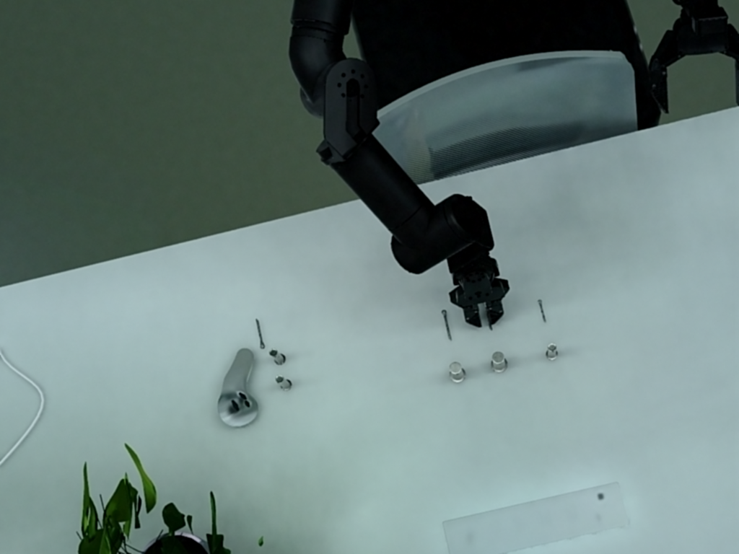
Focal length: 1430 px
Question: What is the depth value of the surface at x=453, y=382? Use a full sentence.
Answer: In this image, the depth of the surface at x=453, y=382 is roughly 2.37 m.

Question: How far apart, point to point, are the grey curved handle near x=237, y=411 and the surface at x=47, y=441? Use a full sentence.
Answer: The vector from the grey curved handle near x=237, y=411 to the surface at x=47, y=441 has a length of 0.34 m.

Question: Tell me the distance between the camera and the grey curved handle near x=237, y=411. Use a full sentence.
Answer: The grey curved handle near x=237, y=411 appears at a camera distance of 2.36 m.

